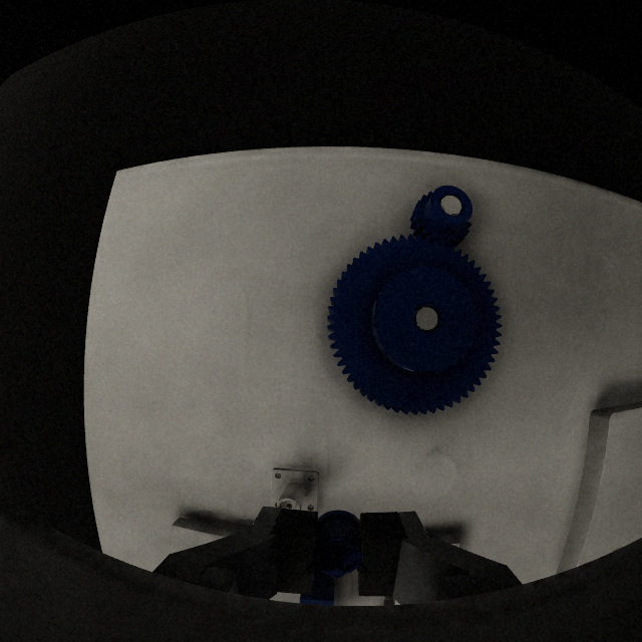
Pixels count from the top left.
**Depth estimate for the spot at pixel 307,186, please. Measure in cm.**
about 12.4 cm

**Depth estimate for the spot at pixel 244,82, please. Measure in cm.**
about 14.2 cm

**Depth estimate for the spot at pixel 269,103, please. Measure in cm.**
about 13.9 cm

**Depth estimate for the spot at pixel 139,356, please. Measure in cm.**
about 12.0 cm

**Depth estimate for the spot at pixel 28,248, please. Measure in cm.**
about 14.0 cm

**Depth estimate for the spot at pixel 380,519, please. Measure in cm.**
about 6.8 cm

